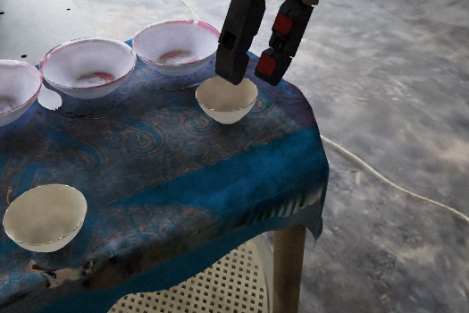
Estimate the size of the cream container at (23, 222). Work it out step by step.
Actual span ≈ 9.6 cm
Edges: (17, 245), (75, 187)
Span in pixels = √((75 - 17)² + (245 - 187)²) = 82 px
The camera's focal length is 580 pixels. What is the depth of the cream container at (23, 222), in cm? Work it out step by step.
Distance from the camera = focal length × actual span / span in pixels = 580 × 9.6 / 82 = 67.9 cm
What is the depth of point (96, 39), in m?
1.037
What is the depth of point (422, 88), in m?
1.828
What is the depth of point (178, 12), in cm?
224.8
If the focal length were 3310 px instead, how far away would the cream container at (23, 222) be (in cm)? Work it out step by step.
Distance from the camera = focal length × actual span / span in pixels = 3310 × 9.6 / 82 = 387.5 cm
